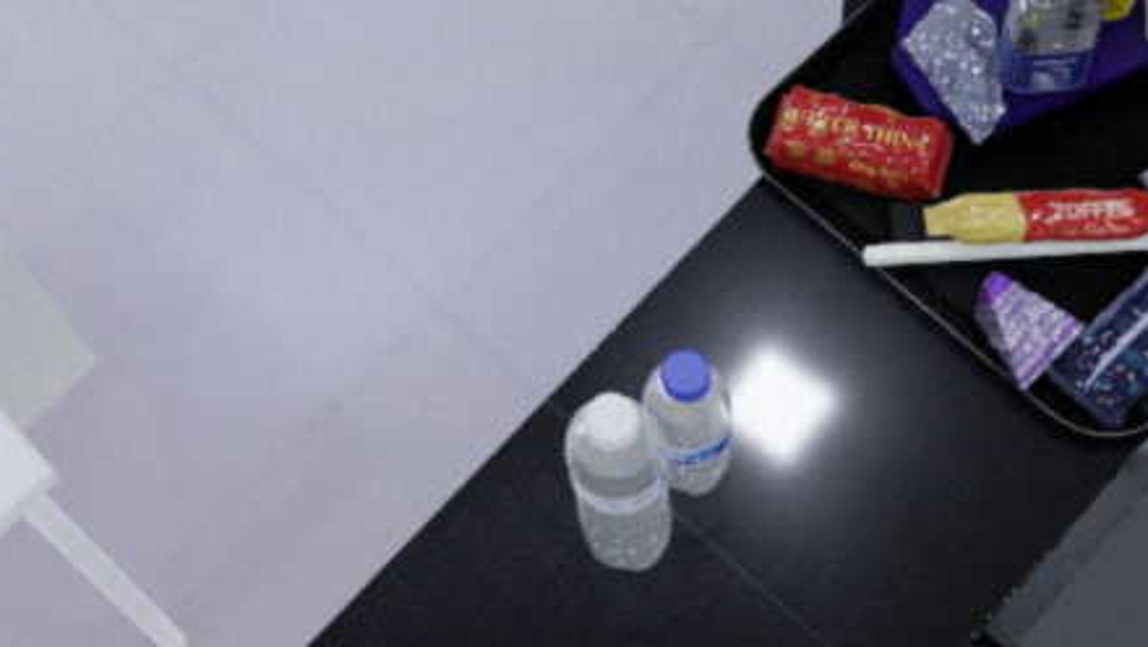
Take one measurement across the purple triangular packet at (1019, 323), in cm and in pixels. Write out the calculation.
True size ≈ 6.6 cm
Opposite edges: (984, 288), (1053, 358)
Size in the image = √((1053 - 984)² + (358 - 288)²) = 98 px
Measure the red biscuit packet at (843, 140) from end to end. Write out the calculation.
True size ≈ 12.6 cm
Opposite edges: (775, 124), (947, 165)
Size in the image = √((947 - 775)² + (165 - 124)²) = 177 px
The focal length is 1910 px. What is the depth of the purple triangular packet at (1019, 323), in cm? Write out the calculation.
Distance from the camera = focal length × true size / size in the image = 1910 × 6.6 / 98 = 128.6 cm
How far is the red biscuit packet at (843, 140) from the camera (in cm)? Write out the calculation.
Distance from the camera = focal length × true size / size in the image = 1910 × 12.6 / 177 = 136.0 cm
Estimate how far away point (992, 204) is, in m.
1.342
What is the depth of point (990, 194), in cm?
135.0
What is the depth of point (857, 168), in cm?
138.9
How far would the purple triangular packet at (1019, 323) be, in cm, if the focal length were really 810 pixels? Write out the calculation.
Distance from the camera = focal length × true size / size in the image = 810 × 6.6 / 98 = 54.6 cm
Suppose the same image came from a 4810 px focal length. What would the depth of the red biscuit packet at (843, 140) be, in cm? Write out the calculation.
Distance from the camera = focal length × true size / size in the image = 4810 × 12.6 / 177 = 342.4 cm
